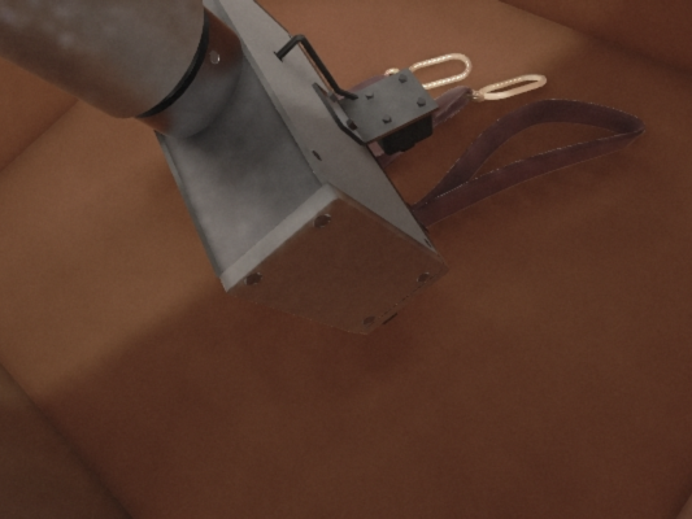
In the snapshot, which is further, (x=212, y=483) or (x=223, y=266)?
(x=212, y=483)

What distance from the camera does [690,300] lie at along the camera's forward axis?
31.5 cm

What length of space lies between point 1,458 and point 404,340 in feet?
0.64

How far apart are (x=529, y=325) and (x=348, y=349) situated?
0.10 metres

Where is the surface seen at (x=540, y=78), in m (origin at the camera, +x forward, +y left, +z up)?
(0.392, -0.122, 0.113)

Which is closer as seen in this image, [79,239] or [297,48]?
[297,48]

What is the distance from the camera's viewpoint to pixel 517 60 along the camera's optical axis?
1.348ft

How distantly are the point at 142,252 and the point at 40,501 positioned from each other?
0.582 ft

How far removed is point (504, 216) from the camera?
0.36 meters

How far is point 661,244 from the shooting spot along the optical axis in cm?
33.2

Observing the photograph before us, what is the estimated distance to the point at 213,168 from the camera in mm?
197

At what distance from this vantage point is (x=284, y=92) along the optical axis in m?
0.20

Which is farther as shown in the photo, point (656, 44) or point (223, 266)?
point (656, 44)

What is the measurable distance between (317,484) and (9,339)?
224mm

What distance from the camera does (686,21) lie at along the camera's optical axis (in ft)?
1.15

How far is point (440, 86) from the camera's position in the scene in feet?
1.36

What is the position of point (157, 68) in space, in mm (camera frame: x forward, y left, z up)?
(176, 52, 53)
